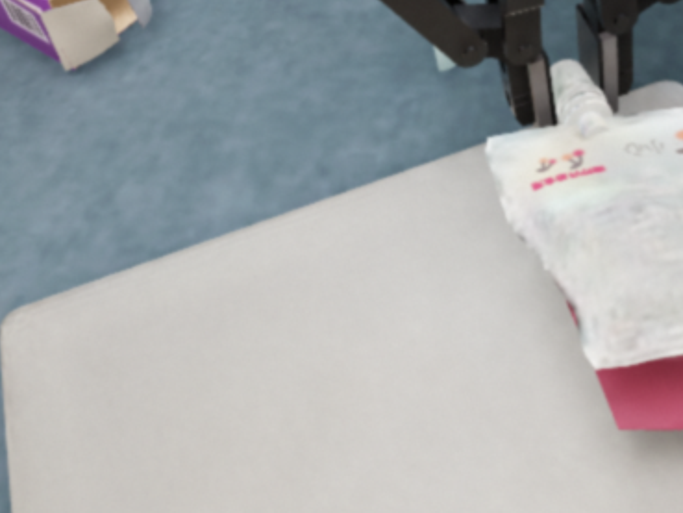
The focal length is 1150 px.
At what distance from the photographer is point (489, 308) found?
1.388 feet

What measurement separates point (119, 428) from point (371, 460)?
0.099 m

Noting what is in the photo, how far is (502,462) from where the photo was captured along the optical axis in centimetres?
38.1

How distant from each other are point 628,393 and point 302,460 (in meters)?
0.118

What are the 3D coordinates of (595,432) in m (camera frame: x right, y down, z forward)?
(0.084, 0.059, 0.380)

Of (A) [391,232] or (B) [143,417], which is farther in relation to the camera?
(A) [391,232]

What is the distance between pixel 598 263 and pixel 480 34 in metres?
0.088

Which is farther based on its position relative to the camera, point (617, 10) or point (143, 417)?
point (143, 417)

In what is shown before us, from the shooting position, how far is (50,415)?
438 millimetres

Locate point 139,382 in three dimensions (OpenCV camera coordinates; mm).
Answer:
(-77, 48, 438)

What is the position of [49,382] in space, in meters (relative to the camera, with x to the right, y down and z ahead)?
(-0.115, 0.049, 0.449)

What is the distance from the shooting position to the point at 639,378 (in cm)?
34.2

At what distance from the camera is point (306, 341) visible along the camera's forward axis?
432 mm

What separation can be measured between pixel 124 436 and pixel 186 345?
0.142ft

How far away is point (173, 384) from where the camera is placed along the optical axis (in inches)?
17.08

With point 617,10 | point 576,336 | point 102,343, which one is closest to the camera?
point 617,10

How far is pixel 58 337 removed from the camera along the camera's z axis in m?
0.463

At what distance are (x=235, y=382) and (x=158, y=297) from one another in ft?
0.195

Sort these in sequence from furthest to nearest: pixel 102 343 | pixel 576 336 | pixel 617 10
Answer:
pixel 102 343
pixel 576 336
pixel 617 10

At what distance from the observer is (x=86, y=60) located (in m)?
0.601

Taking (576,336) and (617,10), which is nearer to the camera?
(617,10)

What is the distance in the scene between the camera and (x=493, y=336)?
0.415m

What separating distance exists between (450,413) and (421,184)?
0.113 metres
